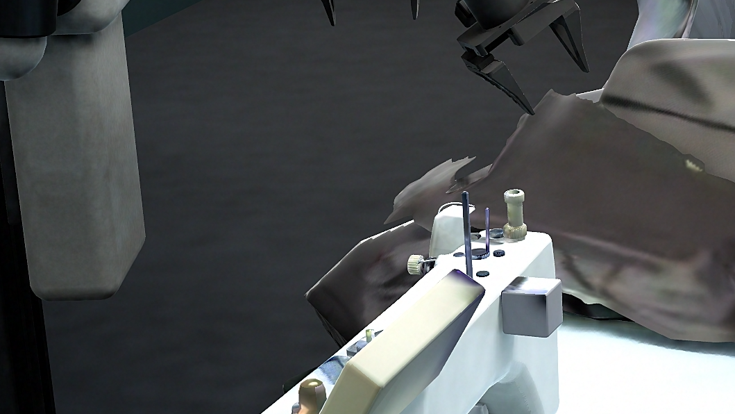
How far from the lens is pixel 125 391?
3811mm

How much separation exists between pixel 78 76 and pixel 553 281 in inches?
27.74

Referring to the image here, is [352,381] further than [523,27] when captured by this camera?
No

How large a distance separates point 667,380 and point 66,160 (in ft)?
2.077

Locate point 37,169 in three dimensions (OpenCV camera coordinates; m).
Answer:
(-0.326, -0.037, 2.172)

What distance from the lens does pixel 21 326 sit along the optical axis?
2.279m

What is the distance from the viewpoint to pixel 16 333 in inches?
89.84

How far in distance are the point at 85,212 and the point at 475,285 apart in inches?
32.32

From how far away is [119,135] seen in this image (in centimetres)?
224.1

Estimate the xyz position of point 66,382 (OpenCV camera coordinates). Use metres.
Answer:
(-0.528, 0.308, 3.866)

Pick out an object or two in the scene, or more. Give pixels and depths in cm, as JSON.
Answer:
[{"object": "white sewing machine", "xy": [492, 337], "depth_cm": 158.8}]

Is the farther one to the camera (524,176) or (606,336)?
(524,176)

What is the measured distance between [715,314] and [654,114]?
0.278 meters

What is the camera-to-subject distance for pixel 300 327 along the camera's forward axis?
4.032m

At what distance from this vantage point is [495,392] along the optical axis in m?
1.676

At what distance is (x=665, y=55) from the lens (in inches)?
89.76

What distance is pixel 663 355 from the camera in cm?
200.5
